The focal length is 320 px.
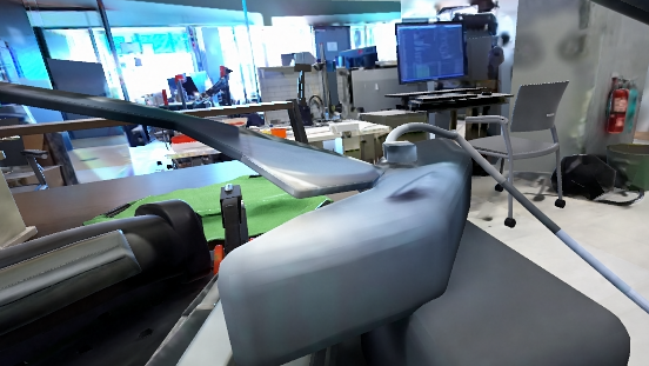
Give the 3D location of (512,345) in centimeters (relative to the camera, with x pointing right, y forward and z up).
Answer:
(4.1, 6.5, -3.5)

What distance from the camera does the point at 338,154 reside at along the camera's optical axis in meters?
0.110

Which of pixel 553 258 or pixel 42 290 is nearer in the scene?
pixel 42 290

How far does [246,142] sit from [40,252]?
125 millimetres

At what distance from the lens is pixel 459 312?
76 mm

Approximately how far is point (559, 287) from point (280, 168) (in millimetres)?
81

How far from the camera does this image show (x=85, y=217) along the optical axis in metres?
0.523

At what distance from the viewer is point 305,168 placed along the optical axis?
0.091 m

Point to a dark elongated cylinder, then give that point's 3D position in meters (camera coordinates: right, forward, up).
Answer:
(121,252), at (-0.092, 0.159, -0.032)

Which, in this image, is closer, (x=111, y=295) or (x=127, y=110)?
(x=127, y=110)

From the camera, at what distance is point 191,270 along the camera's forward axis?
190 mm

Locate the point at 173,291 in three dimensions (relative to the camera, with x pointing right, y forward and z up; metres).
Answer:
(-0.088, 0.201, -0.065)

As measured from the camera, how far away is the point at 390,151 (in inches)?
4.47

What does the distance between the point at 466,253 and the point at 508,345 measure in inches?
1.48

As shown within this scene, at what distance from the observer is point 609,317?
69 mm

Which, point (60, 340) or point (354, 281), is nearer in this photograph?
point (354, 281)

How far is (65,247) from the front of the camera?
15.4 cm

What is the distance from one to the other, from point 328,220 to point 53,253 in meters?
0.139
